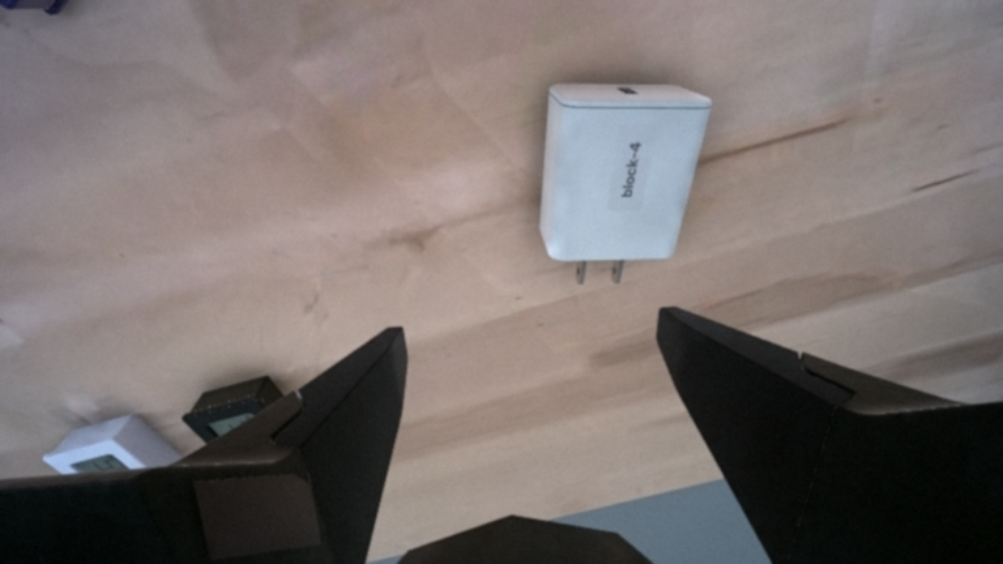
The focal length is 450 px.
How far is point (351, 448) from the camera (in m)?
0.075
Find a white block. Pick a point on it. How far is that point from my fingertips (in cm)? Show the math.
Where the fingertips would meet: pixel (532, 337), depth ≈ 11.2 cm
White block: pixel (614, 145), depth ≈ 11.8 cm
Forward = object depth − fingertip depth = 11.8 − 11.2 = 0.6 cm
Right of the fingertips ≈ 2.2 cm
Down from the fingertips ≈ -5.0 cm
Total distance = √(forward² + right² + down²) = √(0.6² + 2.2² + (-5.0)²) = 5.5 cm
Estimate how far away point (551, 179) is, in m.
0.129
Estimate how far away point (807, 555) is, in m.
0.069
